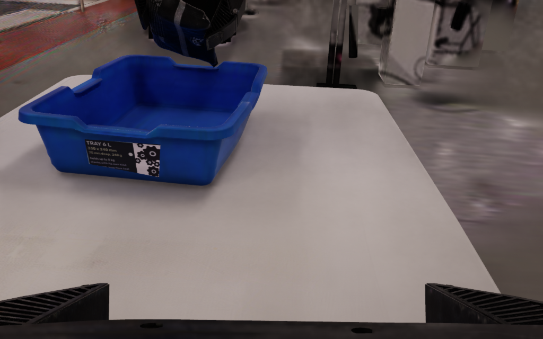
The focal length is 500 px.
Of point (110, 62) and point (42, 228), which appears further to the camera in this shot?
point (110, 62)

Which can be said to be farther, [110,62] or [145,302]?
[110,62]

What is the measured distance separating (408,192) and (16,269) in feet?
1.330

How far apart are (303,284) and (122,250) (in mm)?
164

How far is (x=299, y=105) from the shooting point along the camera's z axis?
858mm

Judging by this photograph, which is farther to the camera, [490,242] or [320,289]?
[490,242]

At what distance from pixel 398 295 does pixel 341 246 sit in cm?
7.9

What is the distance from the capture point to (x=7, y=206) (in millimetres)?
505

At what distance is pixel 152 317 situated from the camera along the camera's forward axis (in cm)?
36.7

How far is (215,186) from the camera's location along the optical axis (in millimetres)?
565

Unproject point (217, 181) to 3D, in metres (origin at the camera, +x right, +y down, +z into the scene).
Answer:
(-0.063, 0.014, 0.575)

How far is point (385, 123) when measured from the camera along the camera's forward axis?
78.8 centimetres

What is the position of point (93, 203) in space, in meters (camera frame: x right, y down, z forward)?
(-0.186, 0.035, 0.518)

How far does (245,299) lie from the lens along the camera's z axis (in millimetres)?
391

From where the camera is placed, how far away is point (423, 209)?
53.6cm

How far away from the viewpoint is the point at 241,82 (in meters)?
0.789

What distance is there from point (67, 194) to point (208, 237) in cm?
17.5

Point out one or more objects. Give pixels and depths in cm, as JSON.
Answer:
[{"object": "blue bin", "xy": [119, 119], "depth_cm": 74.2}]
